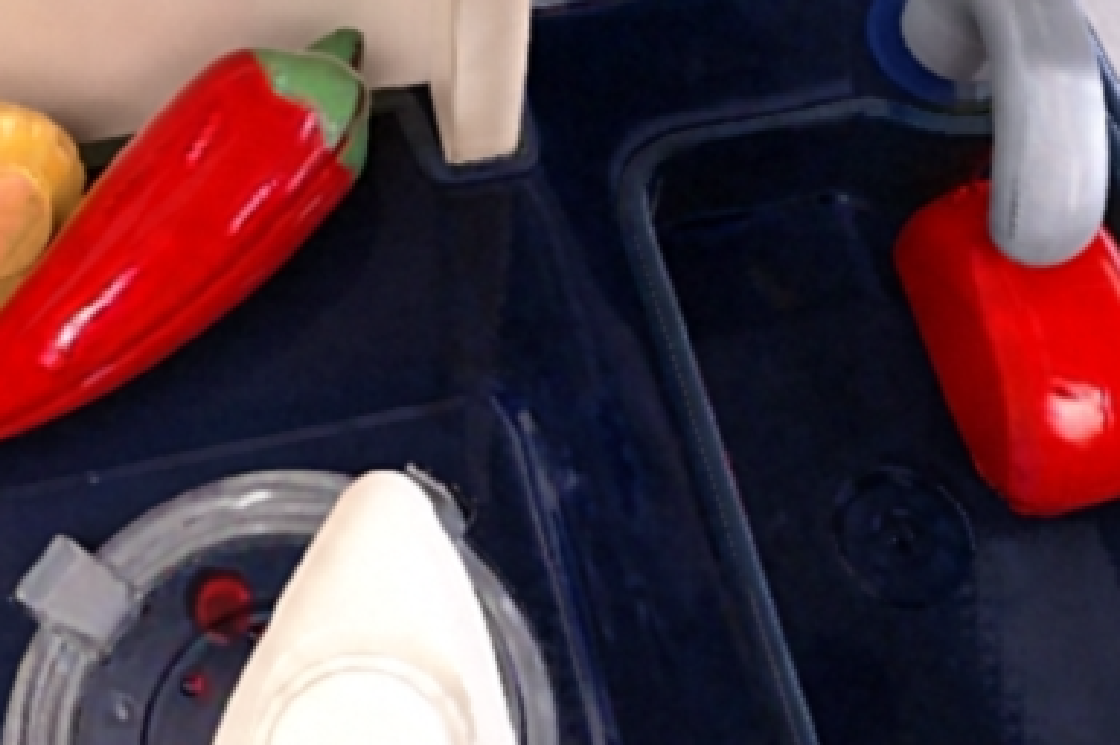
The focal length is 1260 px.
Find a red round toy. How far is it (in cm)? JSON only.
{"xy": [1010, 371], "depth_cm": 21.2}
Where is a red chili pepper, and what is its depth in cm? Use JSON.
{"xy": [205, 234], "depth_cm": 19.2}
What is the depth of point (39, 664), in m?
0.186
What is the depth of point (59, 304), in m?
0.190
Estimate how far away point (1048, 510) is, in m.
0.219
